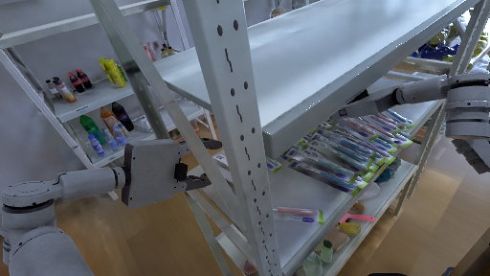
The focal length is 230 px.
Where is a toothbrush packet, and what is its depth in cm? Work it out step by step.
Position in the image: (349, 174)
Edges: (288, 151), (355, 178)
Span in pixels = sqrt((355 - 288)**2 + (178 - 151)**2) = 72 px
Real span ~ 24.2 cm
Depth = focal length * real span / span in pixels = 230 * 24.2 / 72 = 77.3 cm
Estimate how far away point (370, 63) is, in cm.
42.0
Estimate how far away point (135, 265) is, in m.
1.646
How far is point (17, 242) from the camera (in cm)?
32.8
